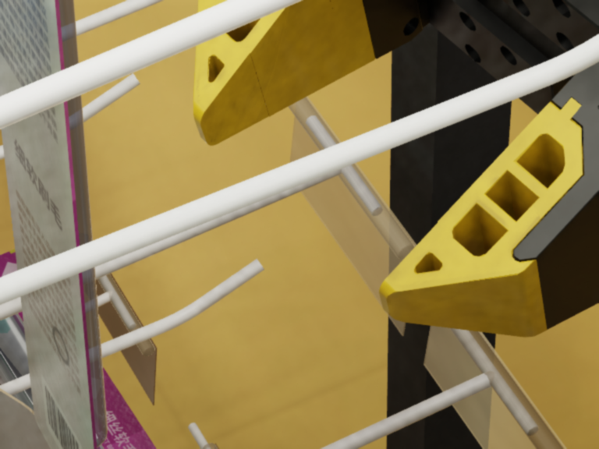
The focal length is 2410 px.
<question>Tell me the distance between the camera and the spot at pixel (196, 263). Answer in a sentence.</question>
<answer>It's 2.14 meters away.</answer>
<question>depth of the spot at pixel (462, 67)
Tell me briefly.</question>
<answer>Approximately 1.11 meters.</answer>
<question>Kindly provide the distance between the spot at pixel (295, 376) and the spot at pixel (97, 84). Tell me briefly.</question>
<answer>About 1.68 meters apart.</answer>
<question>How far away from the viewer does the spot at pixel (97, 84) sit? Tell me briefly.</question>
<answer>Close to 0.39 meters.</answer>
